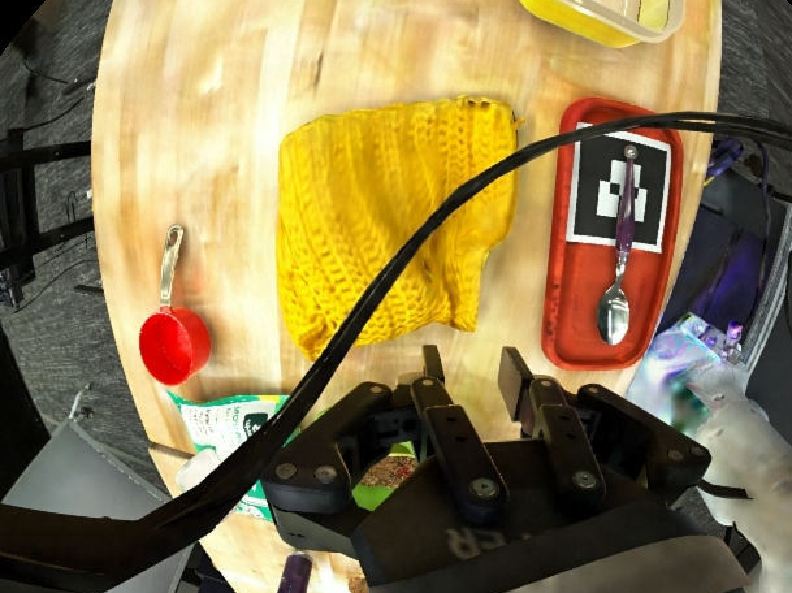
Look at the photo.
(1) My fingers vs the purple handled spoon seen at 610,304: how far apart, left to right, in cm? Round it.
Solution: Close to 15 centimetres right.
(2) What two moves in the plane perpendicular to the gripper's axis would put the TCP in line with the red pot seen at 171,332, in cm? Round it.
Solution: Go 27 centimetres left and 3 centimetres down.
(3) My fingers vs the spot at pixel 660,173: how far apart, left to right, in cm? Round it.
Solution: Close to 18 centimetres right.
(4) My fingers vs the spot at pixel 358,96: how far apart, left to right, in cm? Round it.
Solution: Close to 7 centimetres left.
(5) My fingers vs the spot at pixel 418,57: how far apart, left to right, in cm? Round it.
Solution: Close to 2 centimetres left.
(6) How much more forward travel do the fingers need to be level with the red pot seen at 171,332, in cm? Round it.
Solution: 13 centimetres along the approach axis.
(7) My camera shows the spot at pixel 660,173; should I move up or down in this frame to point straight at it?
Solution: Up in the wrist-cam view.
